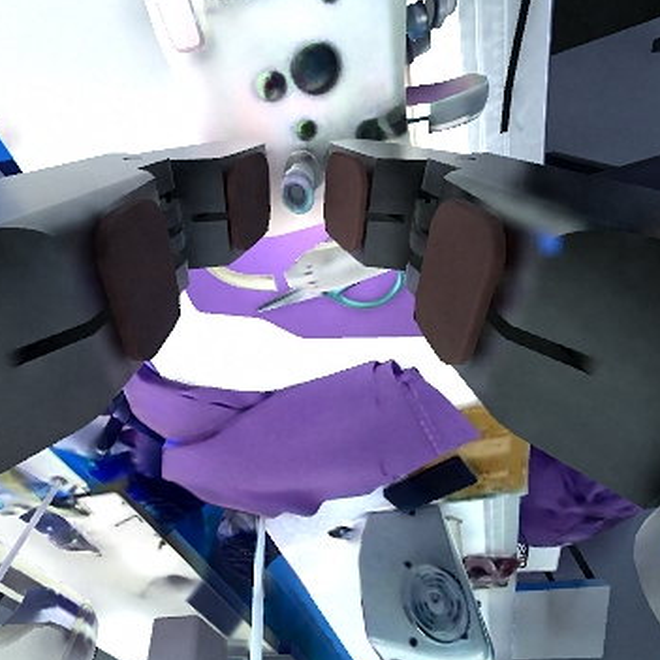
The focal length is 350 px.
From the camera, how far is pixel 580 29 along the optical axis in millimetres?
688

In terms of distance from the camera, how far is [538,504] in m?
0.91

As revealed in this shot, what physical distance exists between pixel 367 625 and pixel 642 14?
118.4cm

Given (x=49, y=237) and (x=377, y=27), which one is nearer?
(x=49, y=237)

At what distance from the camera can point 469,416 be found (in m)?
0.58

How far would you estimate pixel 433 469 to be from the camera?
64.3 cm

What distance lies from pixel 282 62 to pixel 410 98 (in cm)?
9.9

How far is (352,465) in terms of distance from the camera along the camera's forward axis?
0.59 meters

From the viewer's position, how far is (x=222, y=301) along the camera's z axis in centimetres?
42.5

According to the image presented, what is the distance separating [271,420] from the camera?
51.2cm

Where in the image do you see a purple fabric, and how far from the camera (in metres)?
(369, 439), 0.562 metres

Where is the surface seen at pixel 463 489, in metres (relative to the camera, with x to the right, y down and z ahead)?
(0.231, 0.285, 0.696)

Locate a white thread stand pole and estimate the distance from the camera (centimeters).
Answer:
[256, 619], 58.4 centimeters

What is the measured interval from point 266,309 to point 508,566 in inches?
33.17

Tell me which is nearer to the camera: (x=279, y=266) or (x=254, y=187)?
(x=254, y=187)

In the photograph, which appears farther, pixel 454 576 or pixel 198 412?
pixel 454 576

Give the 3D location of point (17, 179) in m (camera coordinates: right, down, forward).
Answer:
(-0.060, -0.029, 0.056)

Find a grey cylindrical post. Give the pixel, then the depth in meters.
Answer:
[298, 194], 0.122 meters

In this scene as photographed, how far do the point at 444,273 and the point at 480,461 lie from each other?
0.66 metres

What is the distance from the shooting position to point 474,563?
2.850 ft

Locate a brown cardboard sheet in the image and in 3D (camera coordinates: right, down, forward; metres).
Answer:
[508, 474], at (0.299, 0.246, 0.673)
